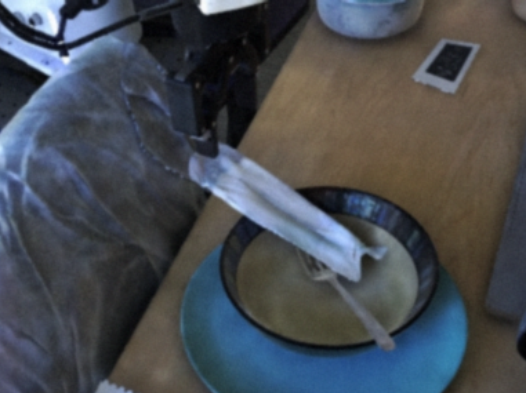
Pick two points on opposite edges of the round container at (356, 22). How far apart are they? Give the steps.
Actual size ~ 12.5 cm
Opposite edges: (321, 19), (416, 19)
Apparent size = 416 - 321 = 95 px
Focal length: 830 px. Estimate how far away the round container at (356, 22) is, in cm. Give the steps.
Distance = focal length * actual size / apparent size = 830 * 12.5 / 95 = 109.2 cm
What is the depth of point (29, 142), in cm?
77.0
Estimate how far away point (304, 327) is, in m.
0.788
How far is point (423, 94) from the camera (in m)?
1.025
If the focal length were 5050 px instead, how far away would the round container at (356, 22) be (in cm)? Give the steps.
Distance = focal length * actual size / apparent size = 5050 * 12.5 / 95 = 664.5 cm
